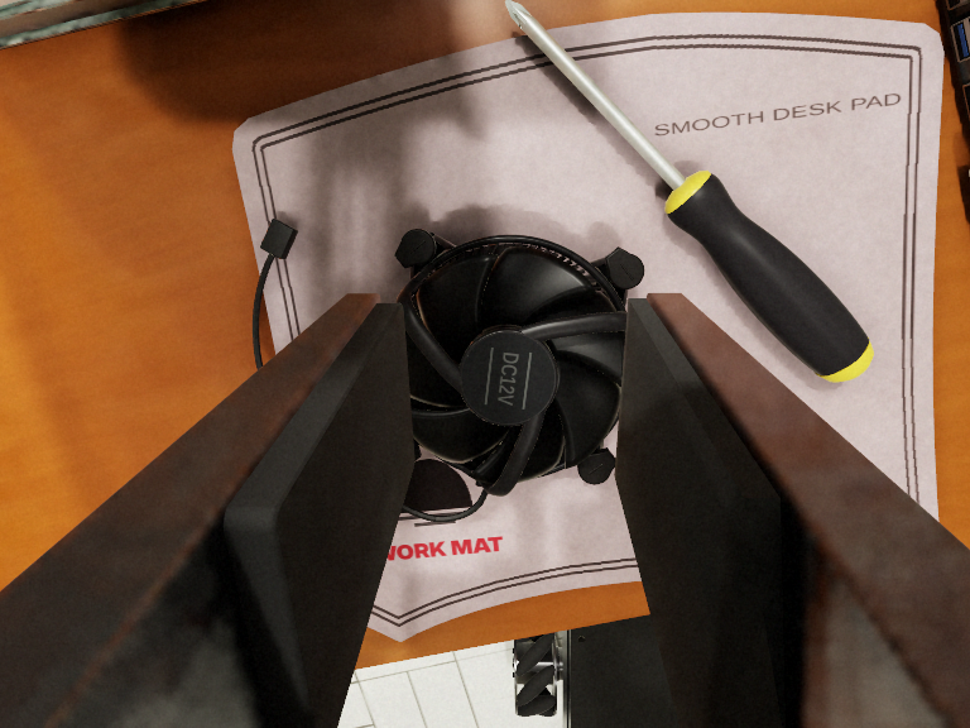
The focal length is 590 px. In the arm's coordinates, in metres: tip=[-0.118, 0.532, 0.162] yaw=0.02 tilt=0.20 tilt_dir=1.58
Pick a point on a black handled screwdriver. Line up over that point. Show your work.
Black handled screwdriver: at (832, 330)
Where the gripper would land: (514, 295)
Gap right in the picture: about 0.115 m
Gap up in the picture: about -0.014 m
Picture right, in the arm's axes = (cos(yaw), sin(yaw)) = (cos(0.02), sin(0.02)) = (1.000, 0.020)
Picture up, in the arm's axes = (-sin(yaw), cos(yaw)) = (-0.020, 1.000)
Move = gap right * picture right + gap up * picture up = 0.115 * (1.000, 0.020) + (-0.014) * (-0.020, 1.000) = (0.115, -0.012) m
New position = tip + move = (-0.118, 0.532) + (0.115, -0.012) = (-0.003, 0.520) m
Length of the move = sqrt(0.115^2 + (-0.012)^2) = 0.116 m
Already lined up (within 0.02 m)? 0.116 >= 0.02, so no
